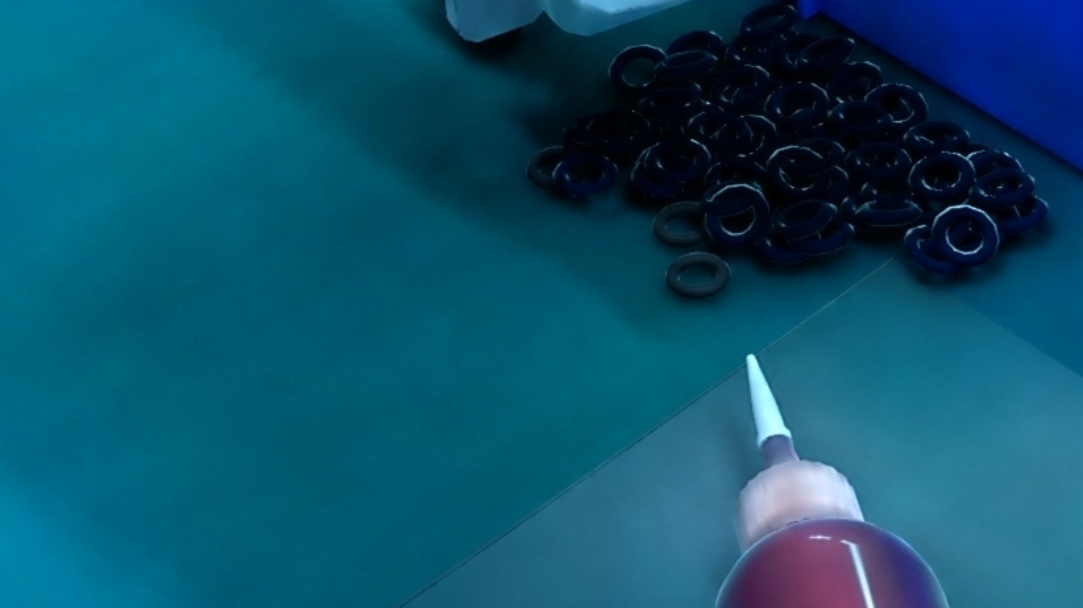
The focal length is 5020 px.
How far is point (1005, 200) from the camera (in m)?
0.863
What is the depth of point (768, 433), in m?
0.800
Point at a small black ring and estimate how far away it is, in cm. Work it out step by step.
Pixel: (672, 283)
Edges: (665, 276), (731, 276)
Size in the image = 731 − 665 = 66 px
Actual size ≈ 1.1 cm
Distance from the camera = focal length × actual size ÷ size in the image = 5020 × 1.1 ÷ 66 = 83.7 cm
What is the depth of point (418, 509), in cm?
82.8
